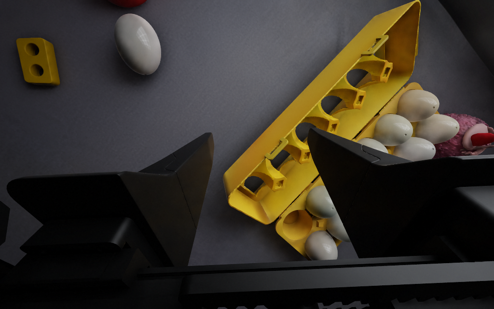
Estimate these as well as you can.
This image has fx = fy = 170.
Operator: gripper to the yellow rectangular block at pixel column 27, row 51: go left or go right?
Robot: I'd say left.
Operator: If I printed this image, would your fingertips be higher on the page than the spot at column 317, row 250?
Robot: Yes.
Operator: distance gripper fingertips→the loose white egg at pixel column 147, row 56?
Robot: 15.0 cm away.
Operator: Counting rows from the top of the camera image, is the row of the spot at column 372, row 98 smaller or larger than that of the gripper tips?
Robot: The row number is smaller for the spot at column 372, row 98.
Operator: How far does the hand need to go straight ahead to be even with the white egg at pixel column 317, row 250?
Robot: It's 0.6 cm.
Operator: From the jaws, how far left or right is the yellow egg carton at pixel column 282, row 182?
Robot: That's 3.2 cm to the right.
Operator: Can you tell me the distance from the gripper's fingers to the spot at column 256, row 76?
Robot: approx 13.9 cm
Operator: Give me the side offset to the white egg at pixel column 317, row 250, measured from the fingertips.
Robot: Probably 7.8 cm to the right.
